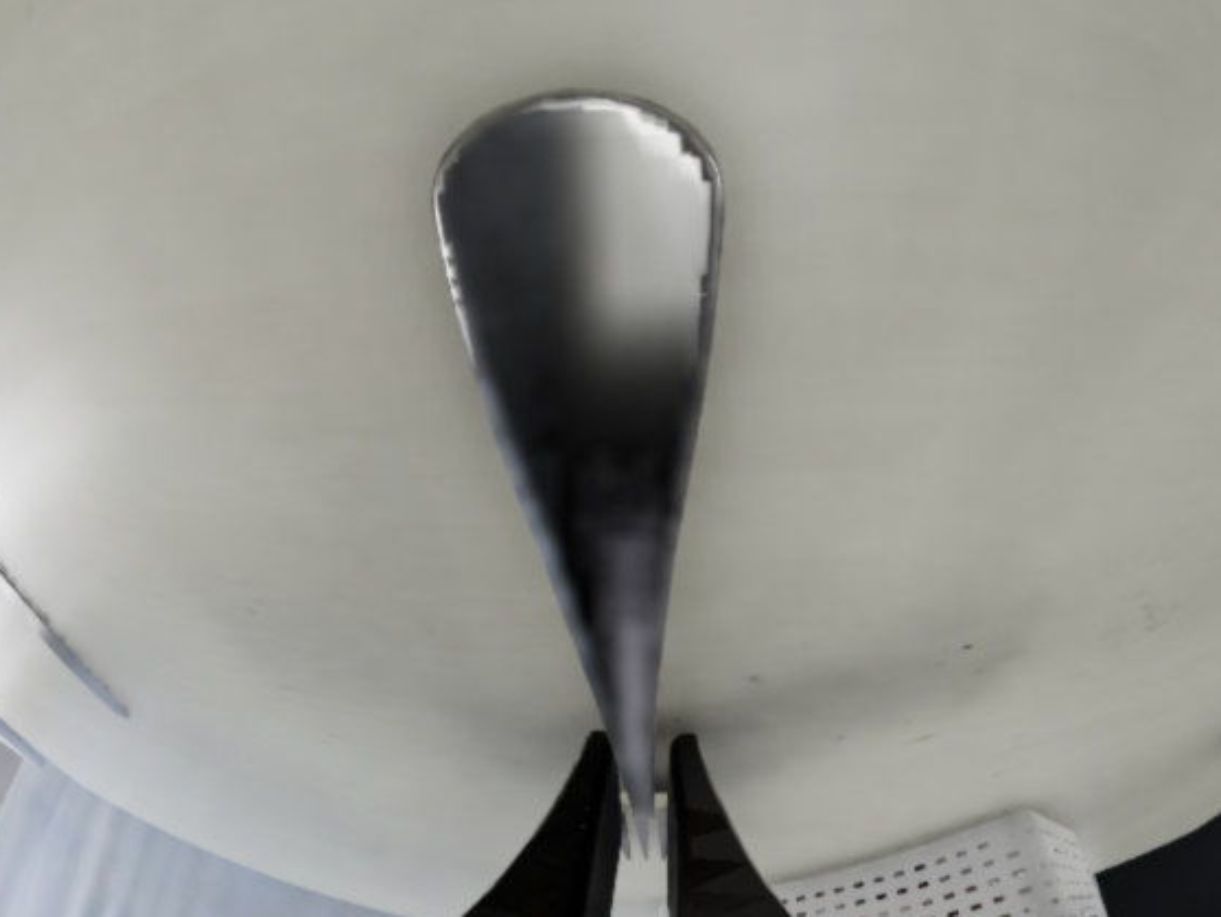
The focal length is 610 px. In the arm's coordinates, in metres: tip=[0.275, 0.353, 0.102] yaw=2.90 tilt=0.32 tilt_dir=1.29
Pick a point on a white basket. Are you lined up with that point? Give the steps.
White basket: at (856, 896)
Where the gripper would land: (646, 740)
Error right in the picture ≈ 0.079 m
Error up in the picture ≈ -0.137 m
Picture right, in the arm's axes = (cos(yaw), sin(yaw)) = (cos(2.90), sin(2.90)) = (-0.971, 0.239)
Picture up, in the arm's axes = (-sin(yaw), cos(yaw)) = (-0.239, -0.971)
Move = error right × picture right + error up × picture up = 0.079 × (-0.971, 0.239) + (-0.137) × (-0.239, -0.971) = (-0.044, 0.152) m
New position = tip + move = (0.275, 0.353) + (-0.044, 0.152) = (0.231, 0.505) m
Distance to move = √((-0.044)² + 0.152²) = 0.158 m
Lined up (within 0.02 m)? 0.158 ≥ 0.02, so no
